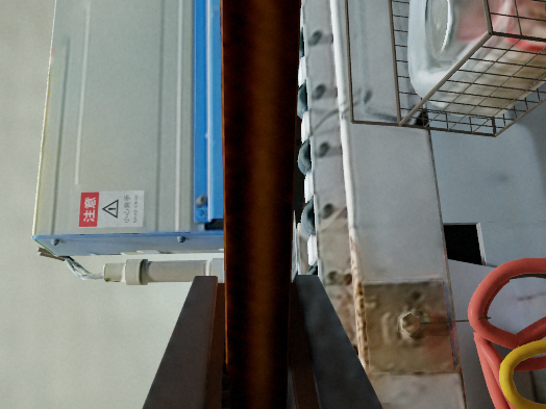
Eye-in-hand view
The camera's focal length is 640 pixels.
**Question:** Before grasping the wire basket at <487, 7>, what lateral and vertical alignment move is needed? Tell me briefly.
**Answer:** The move is 0.142 meters right and 0.063 meters up.

**Question:** Along the direction of approach, how far does the wire basket at <487, 7> lie ahead of the tips? Tell me briefly.
**Answer:** Around 0.278 meters to go.

